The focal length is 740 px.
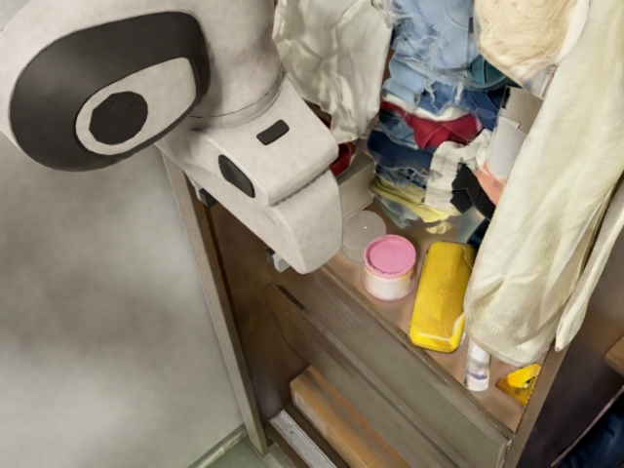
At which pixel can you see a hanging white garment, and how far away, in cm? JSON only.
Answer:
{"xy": [549, 197], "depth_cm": 51.9}

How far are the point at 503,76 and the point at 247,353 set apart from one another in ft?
2.552

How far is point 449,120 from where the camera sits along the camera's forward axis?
2.906ft

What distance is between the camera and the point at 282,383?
5.147 ft

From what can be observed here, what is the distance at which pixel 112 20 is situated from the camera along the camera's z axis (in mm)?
360

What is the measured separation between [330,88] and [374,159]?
0.372 ft

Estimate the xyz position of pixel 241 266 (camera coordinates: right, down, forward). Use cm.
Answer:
(-11.5, 5.3, 120.1)

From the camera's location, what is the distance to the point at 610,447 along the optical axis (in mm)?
1024

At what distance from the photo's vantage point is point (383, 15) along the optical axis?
0.847m

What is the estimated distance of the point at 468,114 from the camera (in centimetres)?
86.8

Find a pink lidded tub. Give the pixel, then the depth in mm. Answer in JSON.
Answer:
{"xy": [375, 286], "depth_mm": 973}

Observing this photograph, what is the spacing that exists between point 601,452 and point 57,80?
0.915 meters

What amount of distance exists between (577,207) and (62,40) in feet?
1.129

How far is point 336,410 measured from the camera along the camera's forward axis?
1528mm

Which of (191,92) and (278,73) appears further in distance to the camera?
(278,73)

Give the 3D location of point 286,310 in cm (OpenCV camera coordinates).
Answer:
(-4.4, 13.0, 125.8)

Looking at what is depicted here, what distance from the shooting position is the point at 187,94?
1.303 ft

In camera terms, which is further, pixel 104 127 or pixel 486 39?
pixel 486 39

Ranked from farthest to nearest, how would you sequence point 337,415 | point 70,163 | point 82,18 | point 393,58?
point 337,415 → point 393,58 → point 70,163 → point 82,18
